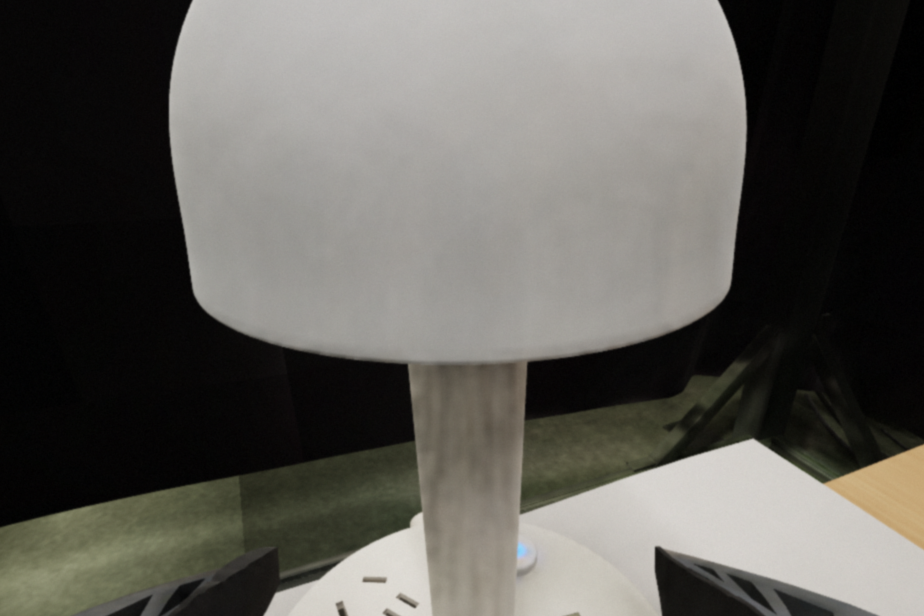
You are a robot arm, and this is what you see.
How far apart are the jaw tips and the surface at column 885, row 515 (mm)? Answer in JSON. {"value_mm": 262}
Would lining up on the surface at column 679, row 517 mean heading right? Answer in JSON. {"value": true}
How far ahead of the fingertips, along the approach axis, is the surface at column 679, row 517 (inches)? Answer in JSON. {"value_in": 5}
